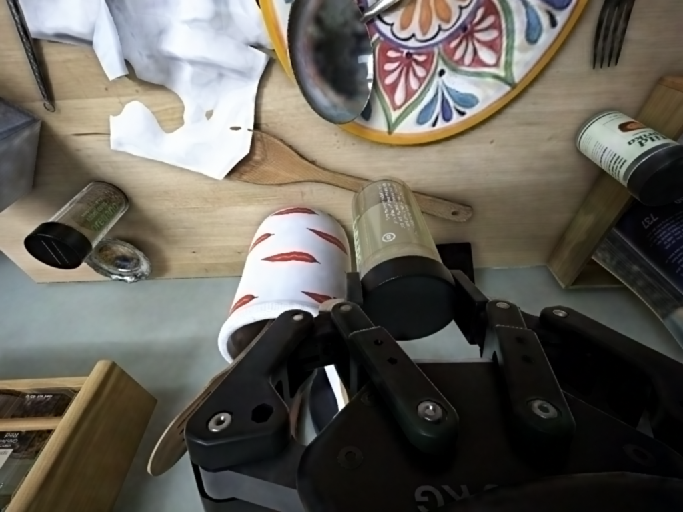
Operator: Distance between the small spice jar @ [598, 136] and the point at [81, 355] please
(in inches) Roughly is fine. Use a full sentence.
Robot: The vector from the small spice jar @ [598, 136] to the point at [81, 355] has a length of 26 inches.
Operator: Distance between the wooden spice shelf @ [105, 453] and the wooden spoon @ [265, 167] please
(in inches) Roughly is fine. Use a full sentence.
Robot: The vector from the wooden spice shelf @ [105, 453] to the wooden spoon @ [265, 167] has a length of 13 inches.
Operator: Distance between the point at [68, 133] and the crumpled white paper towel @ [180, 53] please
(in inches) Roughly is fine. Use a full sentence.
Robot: The vector from the point at [68, 133] to the crumpled white paper towel @ [180, 53] has a length of 7 inches.
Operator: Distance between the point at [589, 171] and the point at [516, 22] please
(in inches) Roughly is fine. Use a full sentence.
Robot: The vector from the point at [589, 171] to the point at [516, 22] has a length of 8 inches.
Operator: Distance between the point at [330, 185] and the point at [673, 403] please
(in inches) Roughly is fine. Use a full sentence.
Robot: The vector from the point at [330, 185] to the point at [673, 403] has a length of 13 inches.
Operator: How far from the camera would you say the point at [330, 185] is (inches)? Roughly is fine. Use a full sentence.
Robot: The point at [330, 185] sits 15 inches from the camera.
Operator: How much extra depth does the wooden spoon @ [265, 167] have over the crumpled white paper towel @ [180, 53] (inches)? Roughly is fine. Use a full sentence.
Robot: Compared with the crumpled white paper towel @ [180, 53], the wooden spoon @ [265, 167] is farther from the lens by 3 inches.
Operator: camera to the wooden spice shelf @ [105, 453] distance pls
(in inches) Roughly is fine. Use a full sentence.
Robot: From the lens, the wooden spice shelf @ [105, 453] is about 11 inches away.
